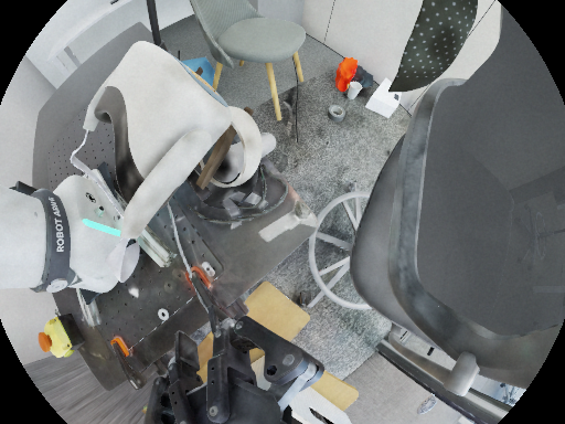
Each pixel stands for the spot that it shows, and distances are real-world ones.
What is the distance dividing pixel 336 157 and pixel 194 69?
1.168 m

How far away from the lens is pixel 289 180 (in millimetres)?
1129

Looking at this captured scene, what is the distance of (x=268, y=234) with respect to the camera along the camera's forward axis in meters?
0.309

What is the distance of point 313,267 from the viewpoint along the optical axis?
77.6cm

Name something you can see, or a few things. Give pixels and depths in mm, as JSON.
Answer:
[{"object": "polka dot cloth", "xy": [424, 52], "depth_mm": 147}, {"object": "chair", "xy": [266, 42], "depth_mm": 768}, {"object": "white box", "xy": [381, 106], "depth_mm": 1217}, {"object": "hand controller", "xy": [254, 142], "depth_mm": 201}, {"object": "headset", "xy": [163, 123], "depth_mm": 118}]

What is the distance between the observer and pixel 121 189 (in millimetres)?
134

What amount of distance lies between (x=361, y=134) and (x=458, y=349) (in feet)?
4.417

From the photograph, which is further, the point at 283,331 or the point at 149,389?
the point at 283,331

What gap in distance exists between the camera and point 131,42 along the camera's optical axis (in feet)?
1.397

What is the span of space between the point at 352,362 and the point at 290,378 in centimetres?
121.6

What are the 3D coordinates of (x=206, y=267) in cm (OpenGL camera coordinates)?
(-10.8, -8.0, -27.8)

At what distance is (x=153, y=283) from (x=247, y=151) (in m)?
0.252

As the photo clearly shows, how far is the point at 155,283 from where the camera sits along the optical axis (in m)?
0.272

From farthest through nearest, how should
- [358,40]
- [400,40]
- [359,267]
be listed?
[358,40] → [400,40] → [359,267]

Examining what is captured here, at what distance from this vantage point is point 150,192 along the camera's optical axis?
0.430ft

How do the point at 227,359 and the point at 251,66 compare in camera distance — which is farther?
the point at 251,66

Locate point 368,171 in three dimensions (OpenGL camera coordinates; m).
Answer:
(0.519, 0.244, -1.174)

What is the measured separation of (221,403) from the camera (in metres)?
0.067
